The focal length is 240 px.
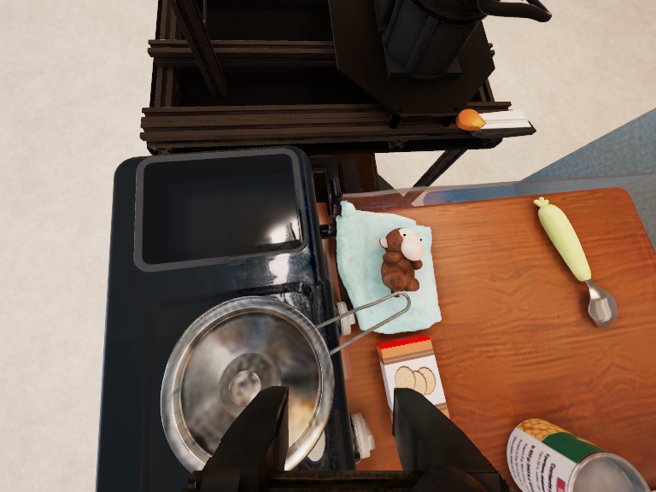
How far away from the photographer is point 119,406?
0.551 feet

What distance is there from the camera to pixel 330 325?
192 millimetres

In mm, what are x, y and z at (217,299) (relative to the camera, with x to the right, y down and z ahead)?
(-89, 43, 191)

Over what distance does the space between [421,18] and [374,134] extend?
112mm

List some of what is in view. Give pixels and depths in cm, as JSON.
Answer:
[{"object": "stove knob", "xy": [363, 429], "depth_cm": 18.9}, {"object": "silver pot", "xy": [367, 330], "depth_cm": 15.7}, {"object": "spoon", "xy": [601, 301], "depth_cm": 24.6}]

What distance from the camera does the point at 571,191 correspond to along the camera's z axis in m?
0.292

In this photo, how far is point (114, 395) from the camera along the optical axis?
169 mm

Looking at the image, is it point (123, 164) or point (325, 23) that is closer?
point (123, 164)

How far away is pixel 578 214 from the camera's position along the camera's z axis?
11.17 inches

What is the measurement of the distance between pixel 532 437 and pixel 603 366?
0.395ft

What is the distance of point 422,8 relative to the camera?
21.6 cm

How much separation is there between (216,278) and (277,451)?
0.457ft

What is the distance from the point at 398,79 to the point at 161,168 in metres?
0.273

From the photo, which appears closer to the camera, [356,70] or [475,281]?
[475,281]

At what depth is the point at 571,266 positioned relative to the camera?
0.844ft

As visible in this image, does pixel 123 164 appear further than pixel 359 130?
No

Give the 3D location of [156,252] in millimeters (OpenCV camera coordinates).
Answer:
(-151, 6, 210)

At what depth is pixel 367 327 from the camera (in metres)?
0.221
